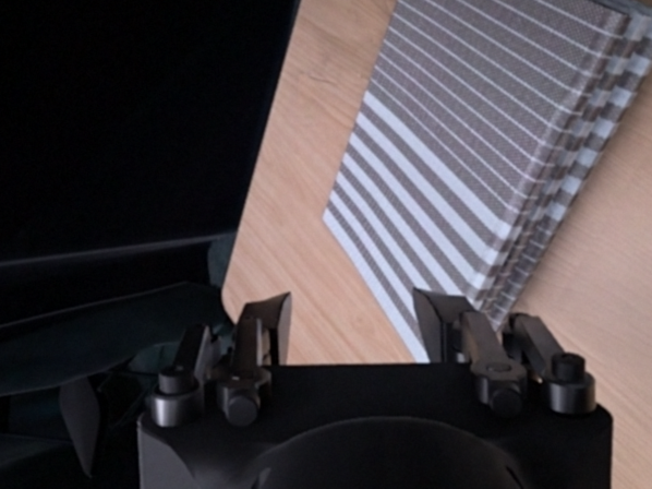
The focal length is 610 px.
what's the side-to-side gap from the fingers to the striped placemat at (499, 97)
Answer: 11.2 centimeters to the right to line up with the striped placemat at (499, 97).
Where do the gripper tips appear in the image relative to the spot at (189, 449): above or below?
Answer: The gripper tips appear above the spot at (189, 449) in the image.
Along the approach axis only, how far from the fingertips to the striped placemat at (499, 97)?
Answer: 20.3 centimeters along the approach axis.
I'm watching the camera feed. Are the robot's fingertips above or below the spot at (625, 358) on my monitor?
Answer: In the camera image, the robot's fingertips are above the spot at (625, 358).
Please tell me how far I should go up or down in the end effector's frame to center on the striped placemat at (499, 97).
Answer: The up/down move of the end effector in its own frame that lines it up with the striped placemat at (499, 97) is 8.2 centimeters up.
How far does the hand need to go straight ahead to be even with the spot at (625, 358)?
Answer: The spot at (625, 358) is 18.0 centimeters ahead.
